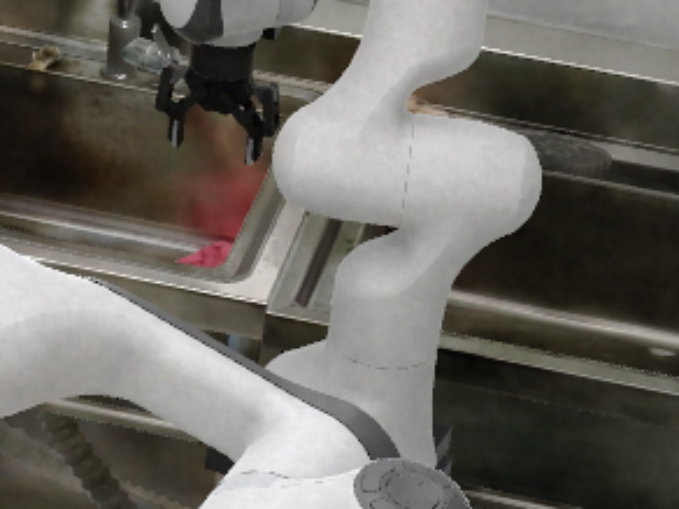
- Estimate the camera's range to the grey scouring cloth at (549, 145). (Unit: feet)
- Around 10.8 ft.
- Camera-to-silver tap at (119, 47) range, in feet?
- Around 10.9 ft.
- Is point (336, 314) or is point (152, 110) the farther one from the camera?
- Point (152, 110).
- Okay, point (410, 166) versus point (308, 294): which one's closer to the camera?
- Point (410, 166).
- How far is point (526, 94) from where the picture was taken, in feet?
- Around 10.9 ft.
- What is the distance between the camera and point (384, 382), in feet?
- Around 8.2 ft.
